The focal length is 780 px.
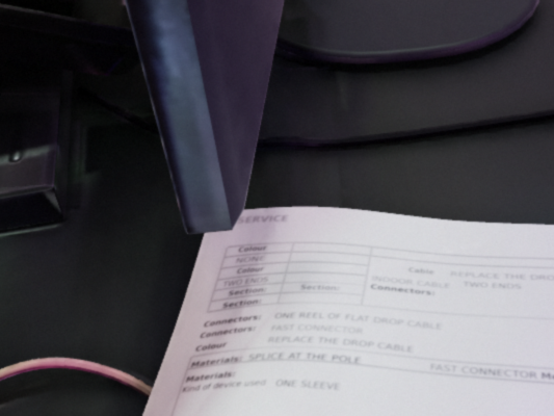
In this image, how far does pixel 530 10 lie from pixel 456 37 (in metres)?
0.047

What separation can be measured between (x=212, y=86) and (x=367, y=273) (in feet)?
0.298

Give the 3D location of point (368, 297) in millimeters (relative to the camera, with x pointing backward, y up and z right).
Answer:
(-244, -28, 29)

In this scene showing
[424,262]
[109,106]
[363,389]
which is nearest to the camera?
[363,389]

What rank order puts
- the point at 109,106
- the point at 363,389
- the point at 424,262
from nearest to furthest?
the point at 363,389 → the point at 424,262 → the point at 109,106

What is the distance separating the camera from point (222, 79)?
196 mm

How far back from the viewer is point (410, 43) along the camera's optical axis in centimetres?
37.7

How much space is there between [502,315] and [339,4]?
225 millimetres

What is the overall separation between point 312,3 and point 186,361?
234mm

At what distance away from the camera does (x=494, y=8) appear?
0.393m

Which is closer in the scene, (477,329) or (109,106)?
(477,329)

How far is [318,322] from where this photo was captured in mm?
238

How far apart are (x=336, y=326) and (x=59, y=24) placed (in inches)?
6.23

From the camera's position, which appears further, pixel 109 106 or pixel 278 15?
pixel 109 106

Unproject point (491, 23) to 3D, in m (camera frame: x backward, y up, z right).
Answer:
(-0.384, 0.091, 0.105)

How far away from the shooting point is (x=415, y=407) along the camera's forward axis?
0.212 meters

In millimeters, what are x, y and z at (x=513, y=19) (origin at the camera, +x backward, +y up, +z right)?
(-385, 93, 117)

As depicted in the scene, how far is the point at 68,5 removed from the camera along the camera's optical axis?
328 mm

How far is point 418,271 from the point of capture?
9.94 inches

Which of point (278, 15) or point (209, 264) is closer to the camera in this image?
point (278, 15)

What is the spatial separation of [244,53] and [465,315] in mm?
103

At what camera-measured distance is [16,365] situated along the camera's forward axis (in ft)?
0.833

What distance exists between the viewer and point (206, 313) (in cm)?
25.7
